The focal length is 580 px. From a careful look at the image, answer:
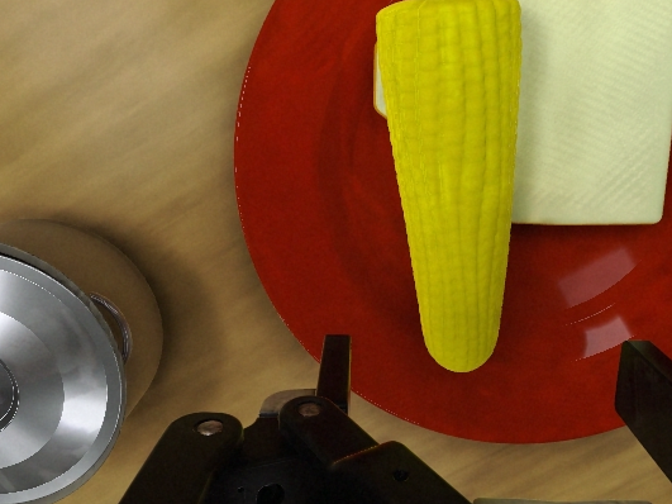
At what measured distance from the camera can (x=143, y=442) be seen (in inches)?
12.10

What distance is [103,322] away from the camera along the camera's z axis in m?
0.231

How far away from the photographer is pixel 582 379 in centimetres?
26.8

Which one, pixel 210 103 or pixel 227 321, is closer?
pixel 210 103

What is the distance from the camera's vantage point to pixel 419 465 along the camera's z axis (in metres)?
0.091

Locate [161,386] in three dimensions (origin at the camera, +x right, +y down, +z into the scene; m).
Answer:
(-0.088, 0.068, 0.299)

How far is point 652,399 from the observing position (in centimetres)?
13.8

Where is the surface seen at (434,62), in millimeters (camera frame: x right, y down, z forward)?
(31, -59, 177)

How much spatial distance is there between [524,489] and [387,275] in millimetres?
139

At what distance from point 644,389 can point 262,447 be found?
9.5 cm

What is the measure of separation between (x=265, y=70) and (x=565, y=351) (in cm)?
18.6

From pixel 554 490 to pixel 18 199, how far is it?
1.000ft

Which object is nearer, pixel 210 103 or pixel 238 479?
pixel 238 479

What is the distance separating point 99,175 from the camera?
0.274 metres

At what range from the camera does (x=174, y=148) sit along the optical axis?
26.9 cm

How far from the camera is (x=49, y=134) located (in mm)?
271

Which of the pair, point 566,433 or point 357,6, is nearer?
point 357,6
